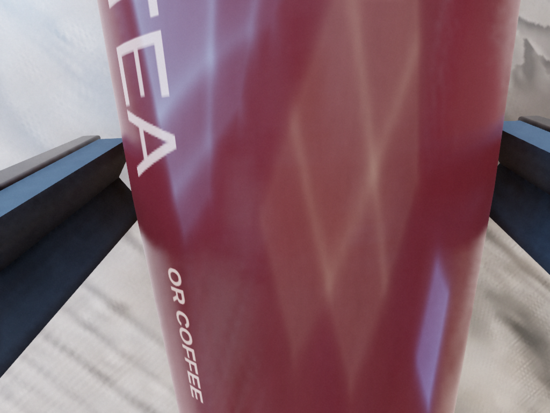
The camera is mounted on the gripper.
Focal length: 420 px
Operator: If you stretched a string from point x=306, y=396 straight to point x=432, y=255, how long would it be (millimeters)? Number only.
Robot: 29
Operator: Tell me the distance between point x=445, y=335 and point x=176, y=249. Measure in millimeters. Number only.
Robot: 46
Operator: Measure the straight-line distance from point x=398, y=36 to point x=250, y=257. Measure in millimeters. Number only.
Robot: 35
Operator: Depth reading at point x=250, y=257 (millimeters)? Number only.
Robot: 60
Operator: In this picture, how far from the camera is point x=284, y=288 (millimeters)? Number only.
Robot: 60
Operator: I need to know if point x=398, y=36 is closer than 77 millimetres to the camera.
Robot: yep
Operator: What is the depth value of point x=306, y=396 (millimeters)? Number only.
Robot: 65
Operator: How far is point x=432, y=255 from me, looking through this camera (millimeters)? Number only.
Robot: 63
